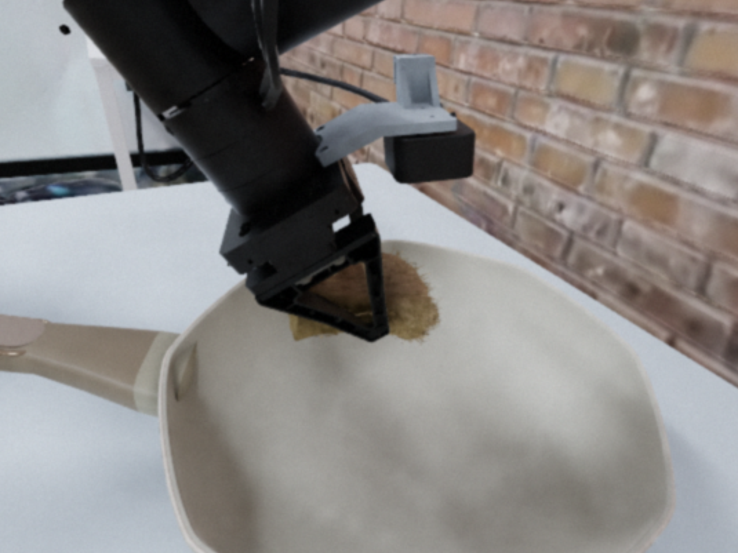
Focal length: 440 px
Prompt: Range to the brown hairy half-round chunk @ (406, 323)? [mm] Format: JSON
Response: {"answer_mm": 262}

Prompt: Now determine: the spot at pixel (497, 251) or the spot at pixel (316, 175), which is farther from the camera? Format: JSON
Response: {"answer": "spot at pixel (497, 251)"}

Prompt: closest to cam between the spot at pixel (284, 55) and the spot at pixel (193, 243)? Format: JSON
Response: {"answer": "spot at pixel (193, 243)"}

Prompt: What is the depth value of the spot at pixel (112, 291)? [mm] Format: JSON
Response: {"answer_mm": 479}

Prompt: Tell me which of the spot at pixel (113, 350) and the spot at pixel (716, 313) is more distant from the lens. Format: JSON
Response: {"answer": "spot at pixel (716, 313)"}

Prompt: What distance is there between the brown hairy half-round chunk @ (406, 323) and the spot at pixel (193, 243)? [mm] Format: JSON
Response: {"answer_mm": 396}

